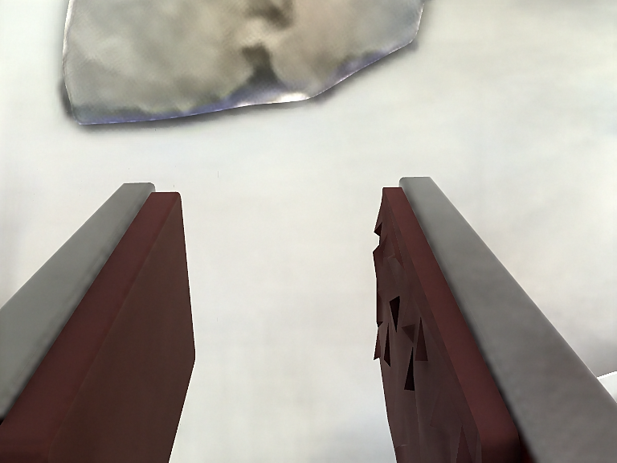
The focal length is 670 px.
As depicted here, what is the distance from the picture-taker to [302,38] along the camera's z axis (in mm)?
279

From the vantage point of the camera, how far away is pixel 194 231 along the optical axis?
0.28 meters

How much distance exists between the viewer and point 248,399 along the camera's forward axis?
26.0cm

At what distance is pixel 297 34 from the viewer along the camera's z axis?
279 millimetres

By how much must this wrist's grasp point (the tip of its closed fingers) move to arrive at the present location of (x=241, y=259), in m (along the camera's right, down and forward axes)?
(-0.024, 0.006, 0.195)

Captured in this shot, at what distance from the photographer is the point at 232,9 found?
0.27 meters

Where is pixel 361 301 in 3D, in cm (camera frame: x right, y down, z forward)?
(2.1, 2.7, 26.5)

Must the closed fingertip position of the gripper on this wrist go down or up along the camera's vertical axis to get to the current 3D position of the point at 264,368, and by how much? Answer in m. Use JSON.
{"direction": "down", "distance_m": 0.048}

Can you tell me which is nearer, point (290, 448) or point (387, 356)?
point (387, 356)

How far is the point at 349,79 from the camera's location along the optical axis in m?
0.29

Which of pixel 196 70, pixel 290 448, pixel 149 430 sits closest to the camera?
pixel 149 430

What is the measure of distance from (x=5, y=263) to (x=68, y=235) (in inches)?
1.11

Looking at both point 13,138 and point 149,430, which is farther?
point 13,138

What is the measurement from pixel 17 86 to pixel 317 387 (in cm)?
18.5

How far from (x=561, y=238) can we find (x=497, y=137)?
0.159 ft

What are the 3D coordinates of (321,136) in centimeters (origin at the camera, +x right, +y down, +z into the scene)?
(0.6, -4.0, 28.2)

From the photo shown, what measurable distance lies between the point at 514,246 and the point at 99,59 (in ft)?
0.62

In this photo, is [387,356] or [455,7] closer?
[387,356]

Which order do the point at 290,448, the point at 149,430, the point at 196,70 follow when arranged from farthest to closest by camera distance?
the point at 196,70 > the point at 290,448 > the point at 149,430

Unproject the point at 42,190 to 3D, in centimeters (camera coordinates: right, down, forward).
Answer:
(-11.2, -1.7, 28.5)

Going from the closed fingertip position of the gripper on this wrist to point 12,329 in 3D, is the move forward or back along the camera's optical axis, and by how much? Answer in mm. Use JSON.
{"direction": "back", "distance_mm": 34}

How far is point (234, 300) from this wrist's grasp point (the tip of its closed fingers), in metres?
0.20

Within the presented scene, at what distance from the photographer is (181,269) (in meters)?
0.07

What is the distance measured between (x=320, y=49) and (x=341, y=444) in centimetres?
15.9

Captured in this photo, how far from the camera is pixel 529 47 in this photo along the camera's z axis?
0.28 metres

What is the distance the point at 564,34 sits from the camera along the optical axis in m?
0.29

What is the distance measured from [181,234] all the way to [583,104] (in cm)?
24.7
